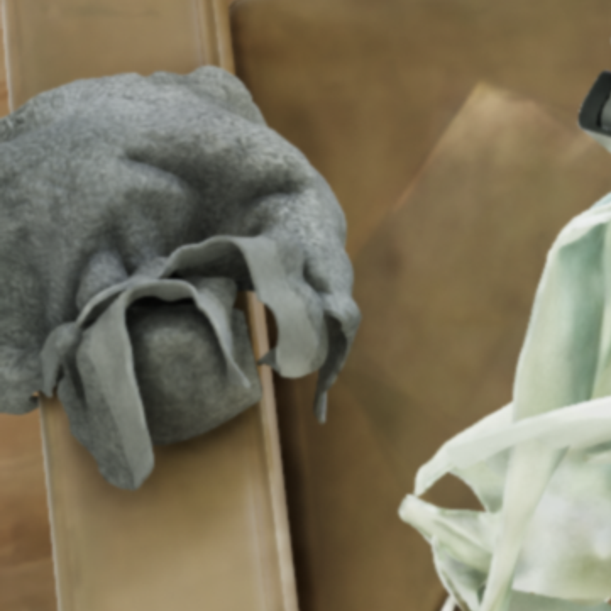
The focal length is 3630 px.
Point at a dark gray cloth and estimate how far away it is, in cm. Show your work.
Pixel: (105, 205)
Edge pixels: (181, 74), (181, 441)
Apparent size = 441 - 74 = 367 px
Real size: about 18.5 cm
Distance from the camera = focal length * real size / apparent size = 3630 * 18.5 / 367 = 183.0 cm
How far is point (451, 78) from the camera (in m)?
2.04
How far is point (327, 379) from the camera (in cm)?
173.2
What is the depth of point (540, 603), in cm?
164.0
